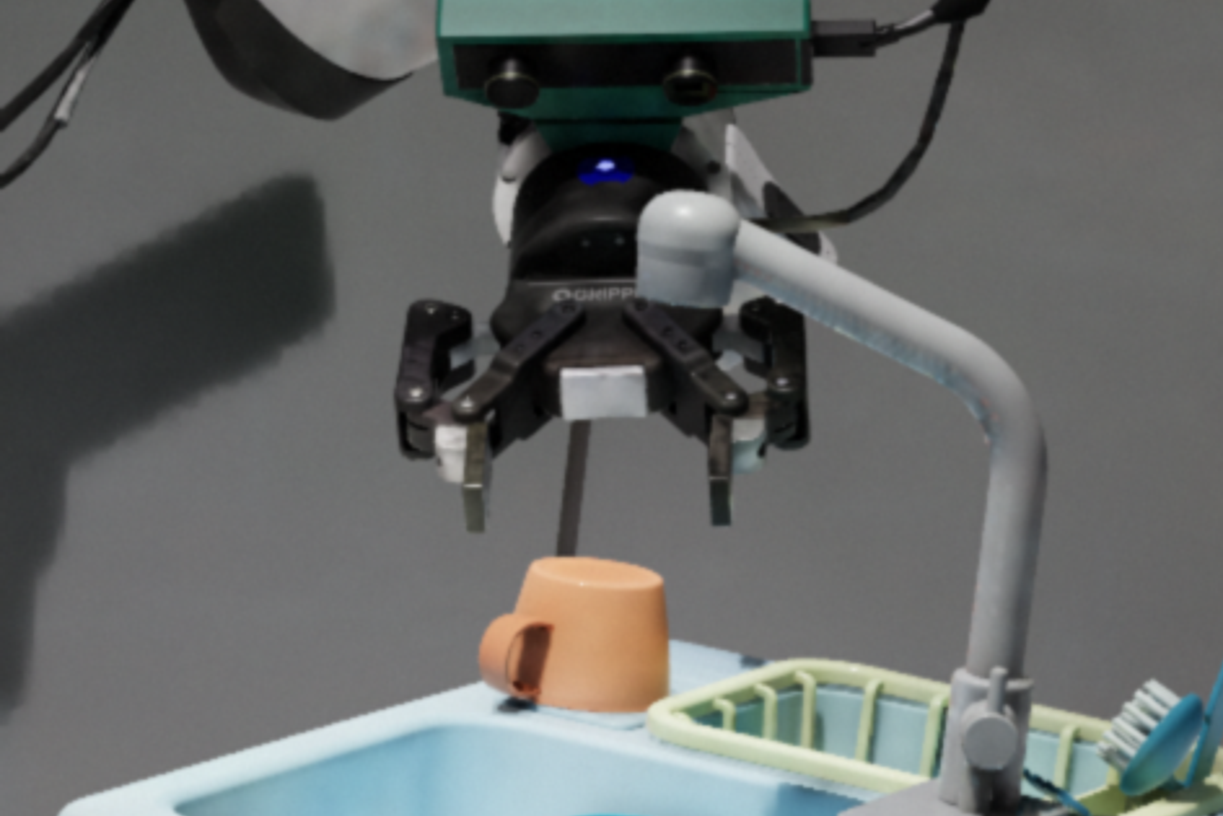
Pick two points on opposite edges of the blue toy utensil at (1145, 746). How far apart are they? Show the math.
Real size ~ 3.7 cm
Edges: (1132, 795), (1163, 686)
Apparent size = sqrt((1163 - 1132)**2 + (795 - 686)**2) = 113 px
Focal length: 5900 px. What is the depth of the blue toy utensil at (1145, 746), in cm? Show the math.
Distance = focal length * real size / apparent size = 5900 * 3.7 / 113 = 193.2 cm
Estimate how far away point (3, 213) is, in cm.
273.7
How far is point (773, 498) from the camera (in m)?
2.687
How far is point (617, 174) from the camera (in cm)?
211.4
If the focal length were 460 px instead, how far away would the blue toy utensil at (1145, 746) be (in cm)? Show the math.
Distance = focal length * real size / apparent size = 460 * 3.7 / 113 = 15.1 cm
